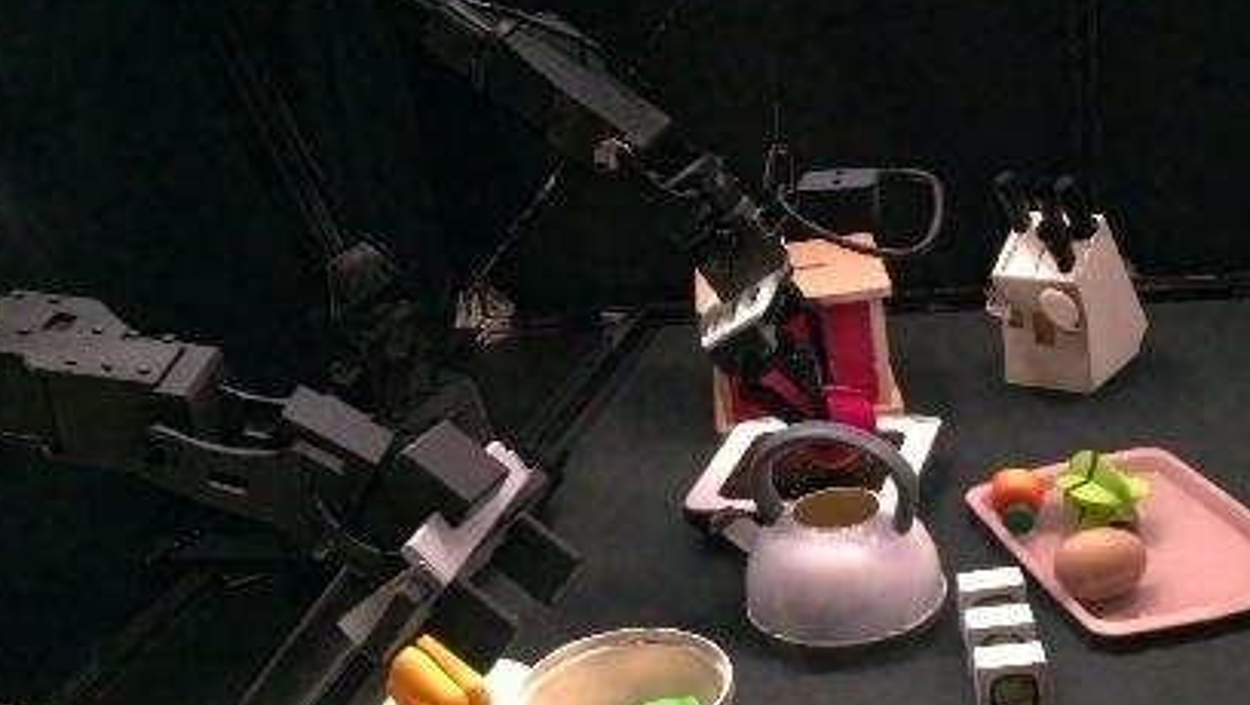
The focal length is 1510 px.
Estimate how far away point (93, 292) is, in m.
1.048
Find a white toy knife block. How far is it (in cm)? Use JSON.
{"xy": [1024, 366], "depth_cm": 118.8}
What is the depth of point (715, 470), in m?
1.064
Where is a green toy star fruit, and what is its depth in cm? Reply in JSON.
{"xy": [1089, 501], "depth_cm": 94.9}
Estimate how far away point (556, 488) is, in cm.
110.4
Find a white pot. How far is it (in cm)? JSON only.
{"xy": [620, 669], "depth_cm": 83.9}
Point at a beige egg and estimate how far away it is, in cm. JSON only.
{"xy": [1098, 553], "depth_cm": 87.5}
